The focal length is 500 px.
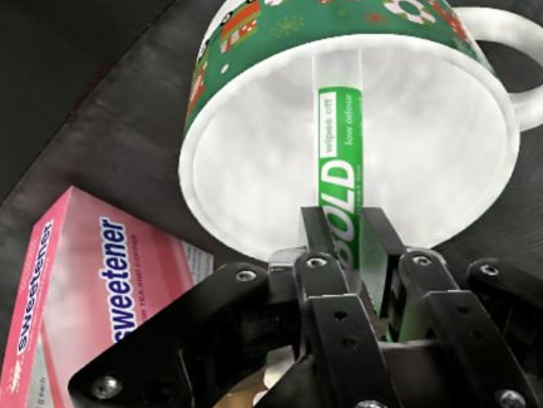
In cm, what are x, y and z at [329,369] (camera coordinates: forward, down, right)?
(8.3, 2.9, 1.0)

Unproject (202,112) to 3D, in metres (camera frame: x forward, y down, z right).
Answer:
(0.143, -0.027, -0.020)

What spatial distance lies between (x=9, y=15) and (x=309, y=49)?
0.504 feet

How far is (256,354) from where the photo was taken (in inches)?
4.84

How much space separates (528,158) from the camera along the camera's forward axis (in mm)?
296

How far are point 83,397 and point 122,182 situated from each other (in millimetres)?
237

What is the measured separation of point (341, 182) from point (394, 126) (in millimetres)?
87

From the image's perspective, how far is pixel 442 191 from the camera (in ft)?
0.68

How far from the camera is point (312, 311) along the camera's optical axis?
3.91 inches

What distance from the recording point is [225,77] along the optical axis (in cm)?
13.9

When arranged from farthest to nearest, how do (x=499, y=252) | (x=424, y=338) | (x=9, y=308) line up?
(x=9, y=308), (x=499, y=252), (x=424, y=338)

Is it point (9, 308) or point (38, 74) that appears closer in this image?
point (38, 74)

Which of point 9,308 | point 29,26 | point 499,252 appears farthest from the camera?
point 9,308

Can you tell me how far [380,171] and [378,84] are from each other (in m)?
0.04

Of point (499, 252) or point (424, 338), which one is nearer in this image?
point (424, 338)

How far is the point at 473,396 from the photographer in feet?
0.25

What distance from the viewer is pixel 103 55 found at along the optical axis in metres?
0.22

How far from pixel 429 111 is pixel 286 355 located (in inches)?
15.85

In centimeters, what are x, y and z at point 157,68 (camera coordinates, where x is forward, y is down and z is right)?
(23.5, -6.7, -5.6)

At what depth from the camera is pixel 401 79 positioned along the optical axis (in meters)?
0.23

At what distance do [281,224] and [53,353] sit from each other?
0.14 metres

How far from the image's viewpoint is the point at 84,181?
0.30m

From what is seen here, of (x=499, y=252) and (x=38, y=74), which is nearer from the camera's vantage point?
(x=38, y=74)
